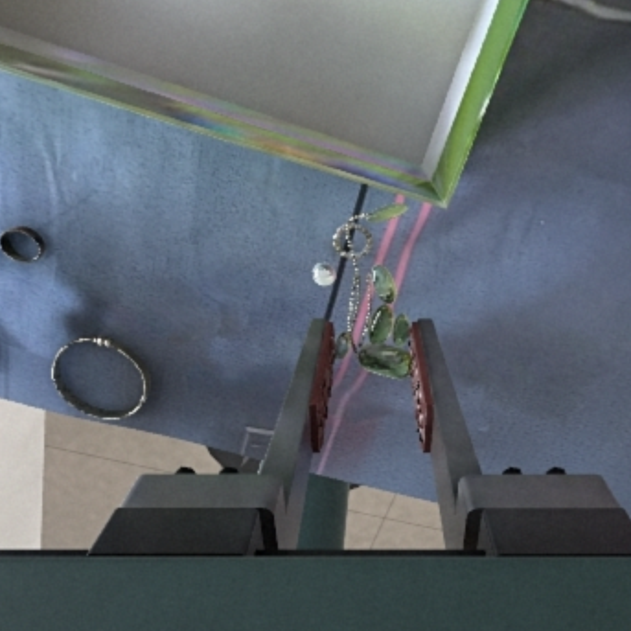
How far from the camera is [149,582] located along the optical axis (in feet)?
0.21

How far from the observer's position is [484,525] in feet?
0.21

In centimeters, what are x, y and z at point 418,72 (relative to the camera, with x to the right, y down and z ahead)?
(5.5, -12.3, 16.1)

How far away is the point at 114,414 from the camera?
1.008 feet

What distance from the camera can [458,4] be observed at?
0.467 ft

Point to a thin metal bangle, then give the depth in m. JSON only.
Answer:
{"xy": [94, 413], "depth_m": 0.307}

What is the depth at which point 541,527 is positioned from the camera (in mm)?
62

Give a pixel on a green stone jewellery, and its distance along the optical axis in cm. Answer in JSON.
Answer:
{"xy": [392, 367], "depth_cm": 12.9}

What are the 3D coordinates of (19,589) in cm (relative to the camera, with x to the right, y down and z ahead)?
(-3.5, 3.2, 6.6)

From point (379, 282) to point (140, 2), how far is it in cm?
17.7

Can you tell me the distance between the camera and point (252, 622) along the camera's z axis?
5.8 cm

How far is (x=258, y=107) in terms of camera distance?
184mm

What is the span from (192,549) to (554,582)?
2.00 inches

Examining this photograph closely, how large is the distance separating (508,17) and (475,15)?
6.6 cm

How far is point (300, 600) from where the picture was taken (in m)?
0.06

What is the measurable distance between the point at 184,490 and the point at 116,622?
0.063 ft
